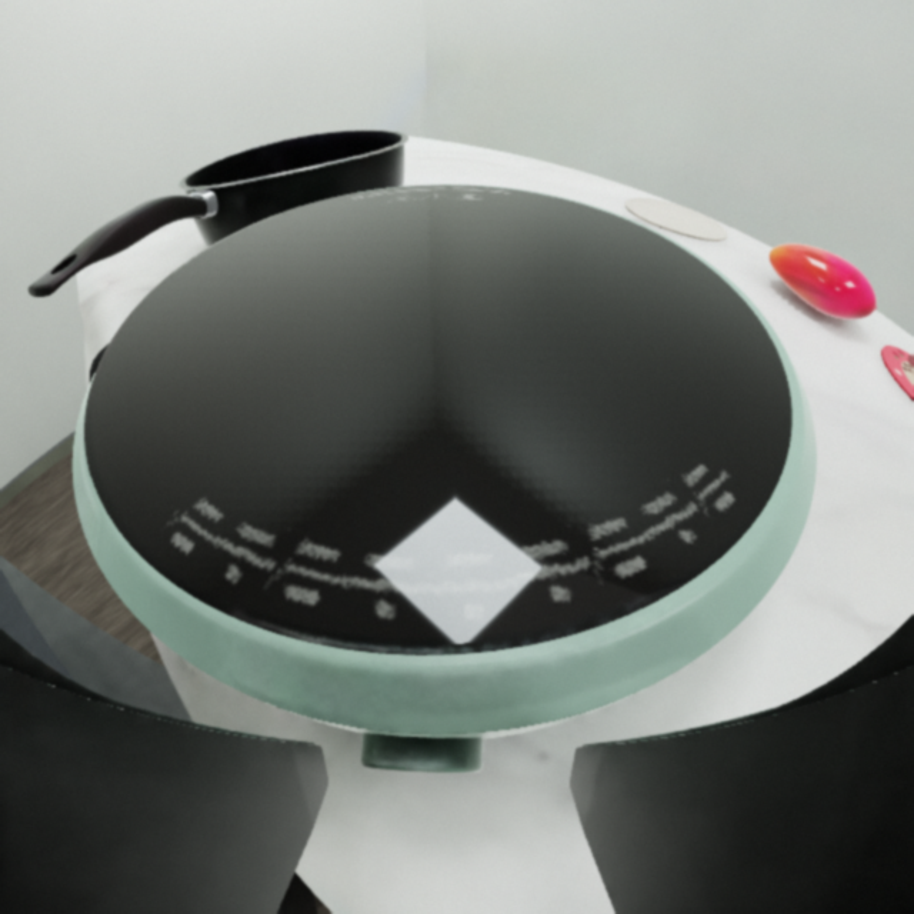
Along where the gripper points, the separation between its tips and the induction cooker is 26 mm.
Along where the gripper points, the separation between its tips and the point at (x=422, y=269) is 83 mm.
Along where the gripper points, the separation between its tips and the point at (x=309, y=220) is 127 mm.
Along where the gripper points, the separation between its tips and the point at (x=753, y=350) is 55 mm.
